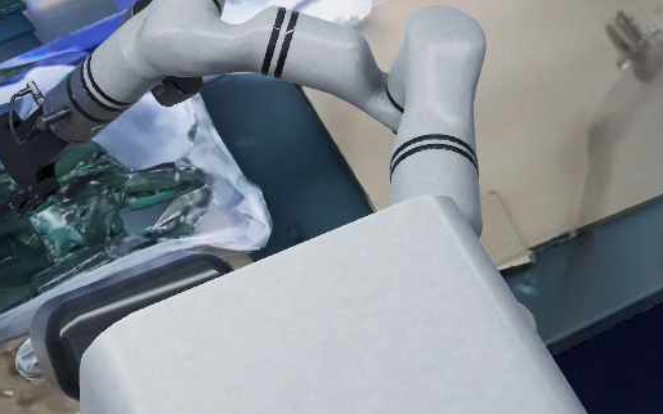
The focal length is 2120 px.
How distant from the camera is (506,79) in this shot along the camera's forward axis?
2.251 metres

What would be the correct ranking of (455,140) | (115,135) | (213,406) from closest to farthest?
1. (213,406)
2. (455,140)
3. (115,135)

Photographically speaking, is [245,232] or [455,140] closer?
[455,140]

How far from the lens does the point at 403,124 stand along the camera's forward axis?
168.9 cm

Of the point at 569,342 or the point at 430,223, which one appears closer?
the point at 430,223

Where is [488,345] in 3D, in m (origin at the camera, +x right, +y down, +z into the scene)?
(0.080, 0.070, 1.074)

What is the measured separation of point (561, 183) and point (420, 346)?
3.748 feet

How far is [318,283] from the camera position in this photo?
3.551 ft

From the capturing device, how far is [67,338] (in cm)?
146.5

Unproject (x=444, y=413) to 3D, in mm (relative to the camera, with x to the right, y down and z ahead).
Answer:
(56, 103, 1052)

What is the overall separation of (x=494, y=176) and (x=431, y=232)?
3.576 ft

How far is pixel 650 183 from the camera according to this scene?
220.2 cm

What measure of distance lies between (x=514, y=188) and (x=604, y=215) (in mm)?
96

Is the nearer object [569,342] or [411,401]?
[411,401]

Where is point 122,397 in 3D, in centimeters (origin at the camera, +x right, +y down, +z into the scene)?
(-10.4, 9.5, 105.4)

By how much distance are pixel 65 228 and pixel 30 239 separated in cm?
4.0

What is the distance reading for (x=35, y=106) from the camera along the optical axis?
207.6 cm

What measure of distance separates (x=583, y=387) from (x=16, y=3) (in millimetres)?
1116

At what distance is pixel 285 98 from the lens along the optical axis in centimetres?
222.6

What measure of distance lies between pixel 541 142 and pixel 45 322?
857 millimetres

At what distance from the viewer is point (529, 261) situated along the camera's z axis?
213.5 centimetres

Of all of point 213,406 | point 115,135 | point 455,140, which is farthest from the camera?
point 115,135

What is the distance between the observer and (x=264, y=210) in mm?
2109
